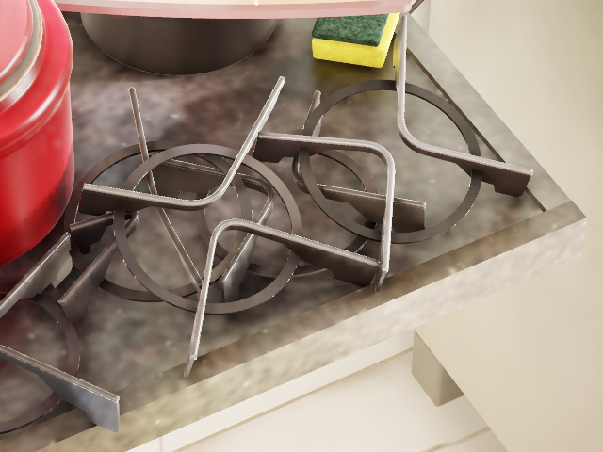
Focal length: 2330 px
| estimated depth of the pan support at (478, 165) | 1.77 metres |
| range to the surface at (422, 407) | 2.83 metres |
| deeper object, the surface at (536, 330) vs the surface at (101, 167) | the surface at (536, 330) |
| the surface at (299, 210) distance from lens | 1.80 metres |
| depth at the surface at (132, 407) | 1.66 metres |
